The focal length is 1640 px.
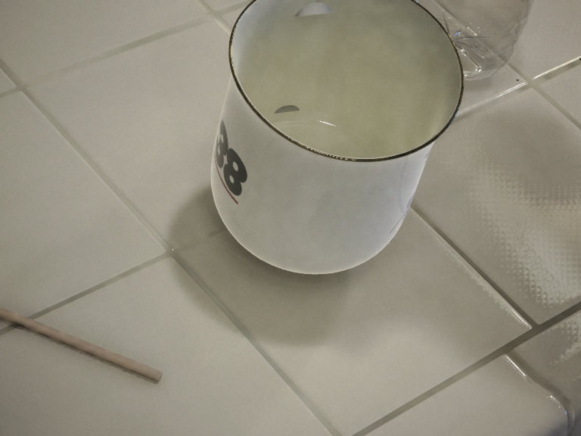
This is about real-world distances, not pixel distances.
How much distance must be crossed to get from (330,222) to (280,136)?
5.1 cm

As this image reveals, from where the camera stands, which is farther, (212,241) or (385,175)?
(212,241)

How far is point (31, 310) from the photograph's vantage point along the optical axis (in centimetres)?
64.2

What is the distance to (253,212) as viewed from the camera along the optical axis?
2.099 feet

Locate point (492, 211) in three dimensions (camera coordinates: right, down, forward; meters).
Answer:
(0.091, -0.003, 0.735)

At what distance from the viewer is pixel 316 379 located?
64.9 centimetres

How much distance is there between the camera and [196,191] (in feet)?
2.311

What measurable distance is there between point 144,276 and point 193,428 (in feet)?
0.249

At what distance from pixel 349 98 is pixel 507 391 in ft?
0.454

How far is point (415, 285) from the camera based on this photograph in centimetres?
69.4

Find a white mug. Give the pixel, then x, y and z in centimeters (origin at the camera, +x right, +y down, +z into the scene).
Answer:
[309, 126], at (0.8, -3.9, 70.0)

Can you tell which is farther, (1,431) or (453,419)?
(453,419)

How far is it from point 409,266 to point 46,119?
170 mm

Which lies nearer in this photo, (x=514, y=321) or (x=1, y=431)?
(x=1, y=431)

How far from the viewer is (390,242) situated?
709 millimetres

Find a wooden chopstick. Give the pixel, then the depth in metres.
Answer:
(76, 344), 0.632 metres

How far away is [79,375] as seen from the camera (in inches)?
24.63

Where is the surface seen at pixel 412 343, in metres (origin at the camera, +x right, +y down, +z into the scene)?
(0.050, 0.051, 0.672)

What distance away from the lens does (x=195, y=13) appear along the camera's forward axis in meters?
0.786
